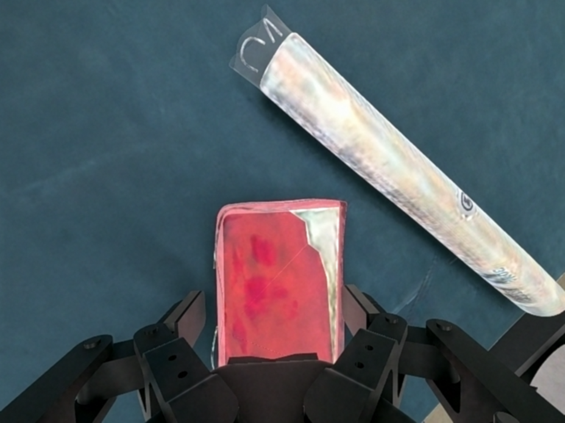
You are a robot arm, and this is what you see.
Question: Work out which of the white long roll @ (424, 190) and the surface at (90, 382) is closer to the camera.
A) the white long roll @ (424, 190)
B) the surface at (90, 382)
Answer: B

Question: How far back from the lens is the surface at (14, 114)?
A) 11.9 cm
B) 26.0 cm
C) 124.9 cm
D) 57.0 cm
Answer: A

Question: How much depth separates the surface at (189, 370) from the surface at (163, 62)?
A) 12.7 cm
B) 7.0 cm
C) 23.2 cm
Answer: B

Question: What's the depth to the surface at (289, 156)?
A) 32.6 cm
B) 15.6 cm
C) 7.4 cm
D) 68.4 cm
Answer: B

Question: What's the camera's distance to the surface at (109, 111)?
A) 12.9 cm
B) 25.5 cm
C) 18.1 cm
Answer: A

Question: Report the point-to-point distance between the surface at (289, 156) and the white long roll @ (424, 190).
A) 9.2 cm
B) 2.4 cm
C) 3.8 cm
D) 5.9 cm
Answer: A

